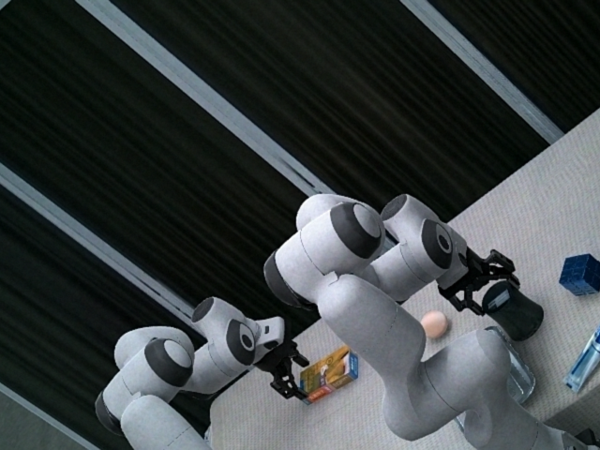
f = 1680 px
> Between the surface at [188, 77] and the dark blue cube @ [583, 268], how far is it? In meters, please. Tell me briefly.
Close to 1.09 m.
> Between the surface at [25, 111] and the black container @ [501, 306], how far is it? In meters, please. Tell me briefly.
Close to 1.27 m.
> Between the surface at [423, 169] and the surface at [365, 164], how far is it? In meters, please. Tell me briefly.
Close to 0.15 m.
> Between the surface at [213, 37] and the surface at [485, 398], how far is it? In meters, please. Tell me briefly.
Close to 1.31 m.
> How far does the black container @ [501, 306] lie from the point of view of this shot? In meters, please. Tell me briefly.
3.36 m from the camera.
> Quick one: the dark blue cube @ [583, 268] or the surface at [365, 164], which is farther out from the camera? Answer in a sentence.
The surface at [365, 164] is more distant.
